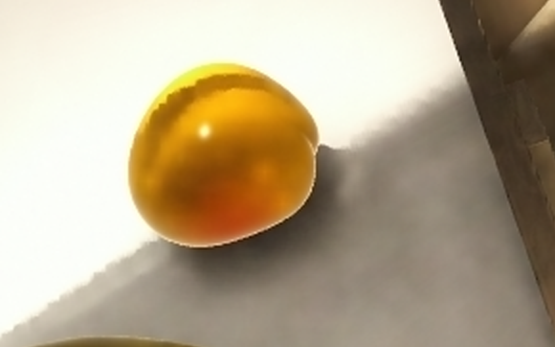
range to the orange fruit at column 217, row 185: 501 mm
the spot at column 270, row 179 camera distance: 505 mm
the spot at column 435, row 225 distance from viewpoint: 503 mm
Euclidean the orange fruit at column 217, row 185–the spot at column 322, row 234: 40 mm
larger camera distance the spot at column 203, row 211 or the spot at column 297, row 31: the spot at column 297, row 31
